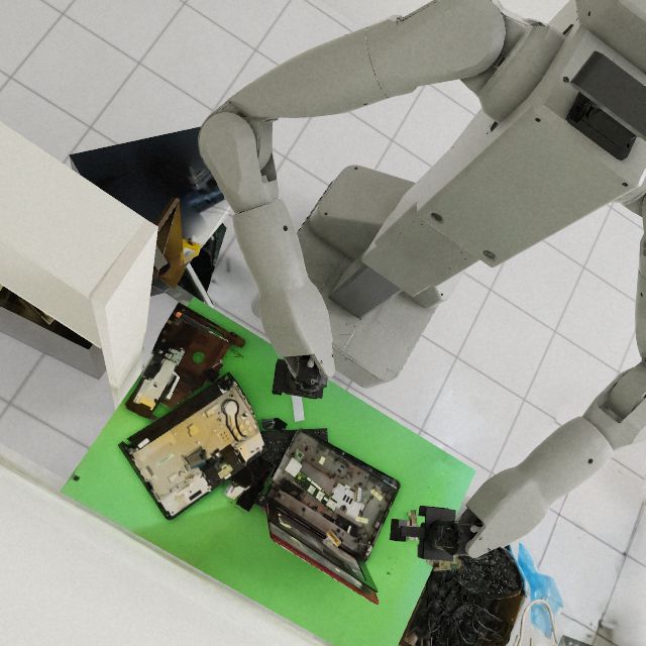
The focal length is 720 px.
the brown laptop bottom cover located at (159, 386) depth estimate (meters) = 1.53
the black keyboard located at (274, 455) depth value (meters) = 1.57
depth of the point at (170, 398) (meters) = 1.53
